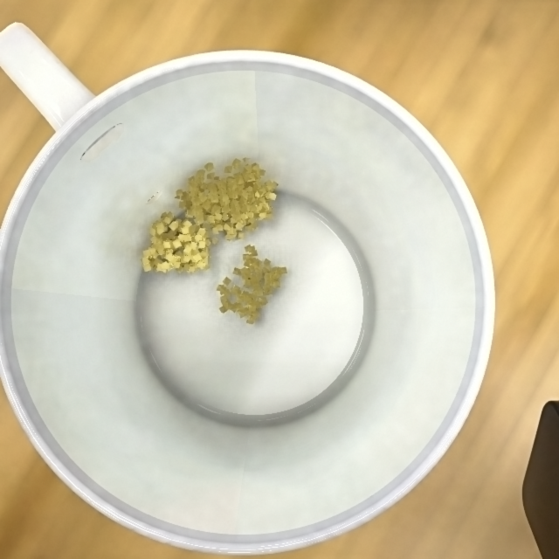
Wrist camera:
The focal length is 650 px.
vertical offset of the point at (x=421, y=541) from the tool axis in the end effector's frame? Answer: down: 7.6 cm
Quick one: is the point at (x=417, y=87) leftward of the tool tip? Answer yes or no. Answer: no
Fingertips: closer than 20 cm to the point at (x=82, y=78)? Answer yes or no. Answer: yes
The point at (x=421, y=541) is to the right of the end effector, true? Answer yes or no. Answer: yes
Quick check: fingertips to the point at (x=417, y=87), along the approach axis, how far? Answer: 9.6 cm
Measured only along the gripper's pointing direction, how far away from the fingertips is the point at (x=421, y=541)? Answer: 2.8 cm
